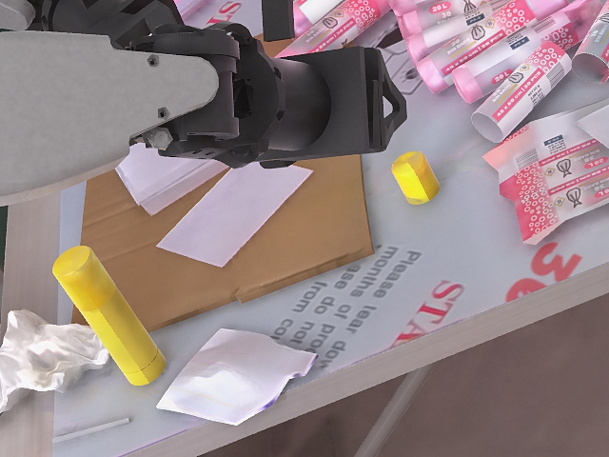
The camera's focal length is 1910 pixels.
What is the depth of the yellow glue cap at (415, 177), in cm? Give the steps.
True size ≈ 3.8 cm
Endpoints: (403, 154), (427, 201)
Size in pixels = √((427 - 403)² + (201 - 154)²) = 53 px
Distance = focal length × true size / size in pixels = 1910 × 3.8 / 53 = 136.9 cm
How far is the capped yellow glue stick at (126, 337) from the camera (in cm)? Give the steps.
True size ≈ 3.0 cm
Endpoints: (107, 351), (143, 326)
Size in pixels = √((143 - 107)² + (351 - 326)²) = 44 px
Distance = focal length × true size / size in pixels = 1910 × 3.0 / 44 = 130.2 cm
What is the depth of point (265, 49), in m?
1.60
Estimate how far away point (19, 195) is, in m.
1.08
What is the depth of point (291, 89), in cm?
117.2
